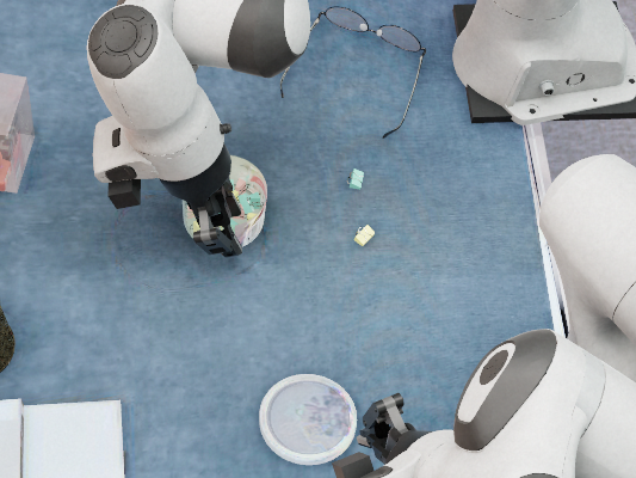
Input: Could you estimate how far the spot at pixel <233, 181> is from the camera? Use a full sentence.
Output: Seen from the camera, the spot at pixel <233, 181> lies at a depth of 1.77 m.
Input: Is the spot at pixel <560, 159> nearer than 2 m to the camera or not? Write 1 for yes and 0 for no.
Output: 0
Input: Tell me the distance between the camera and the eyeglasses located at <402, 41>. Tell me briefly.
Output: The depth of the eyeglasses located at <402, 41> is 1.91 m.
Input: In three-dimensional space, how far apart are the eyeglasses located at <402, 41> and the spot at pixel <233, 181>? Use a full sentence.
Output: The eyeglasses located at <402, 41> and the spot at pixel <233, 181> sit about 0.30 m from each other.
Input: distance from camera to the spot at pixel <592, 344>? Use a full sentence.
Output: The camera sees the spot at pixel <592, 344> at a depth of 1.44 m.
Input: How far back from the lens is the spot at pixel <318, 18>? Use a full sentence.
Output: The spot at pixel <318, 18> is at a depth of 1.92 m.
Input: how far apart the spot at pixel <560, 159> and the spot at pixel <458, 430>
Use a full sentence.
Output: The 3D distance between the spot at pixel <560, 159> and the spot at pixel <458, 430> comes to 1.64 m.
